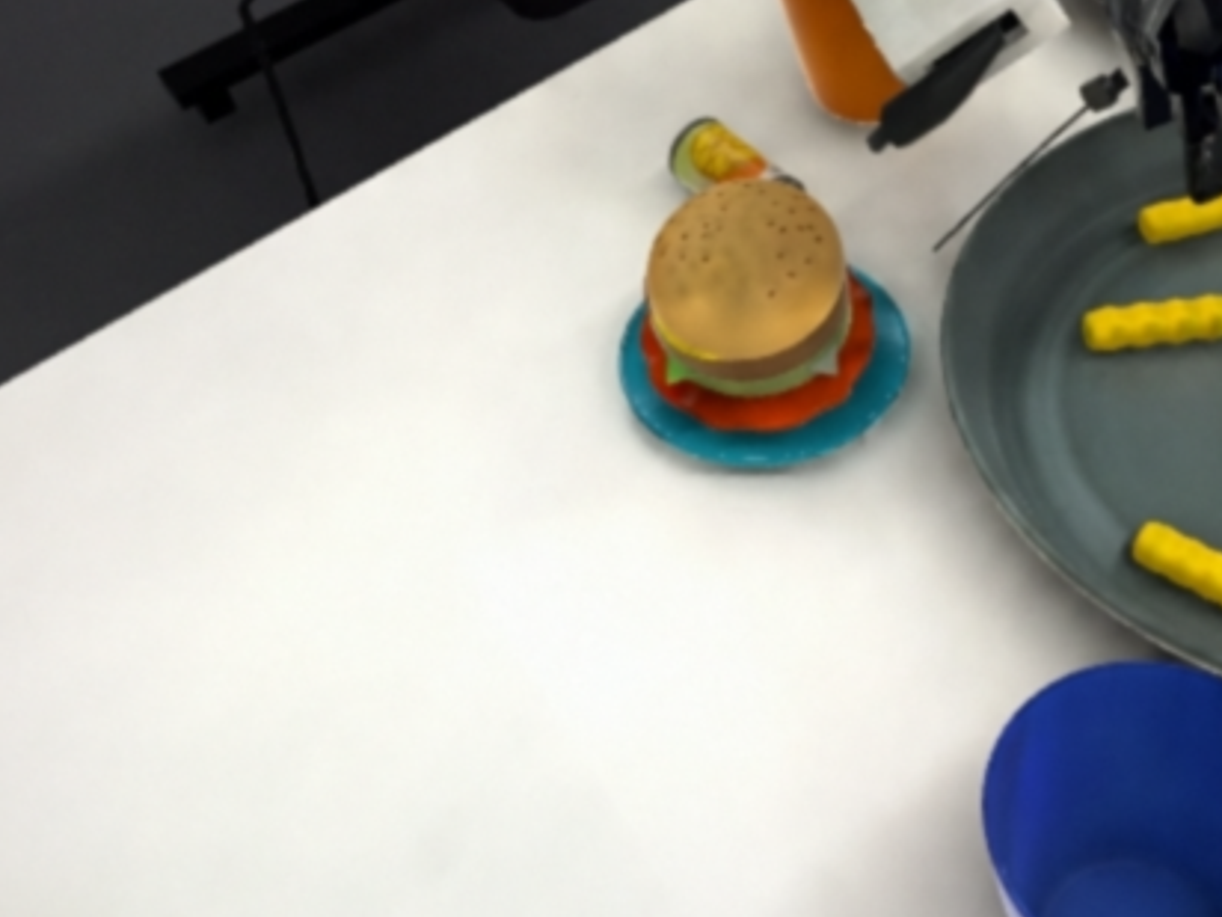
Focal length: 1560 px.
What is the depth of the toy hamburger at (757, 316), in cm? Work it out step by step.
True span: about 8.4 cm
Edge pixels: (757, 178), (757, 430)
Span in the image = 430 - 178 = 252 px
Depth = focal length * true span / span in the image = 1560 * 8.4 / 252 = 52.0 cm
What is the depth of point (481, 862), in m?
0.445
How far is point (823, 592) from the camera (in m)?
0.491
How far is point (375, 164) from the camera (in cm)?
181.6
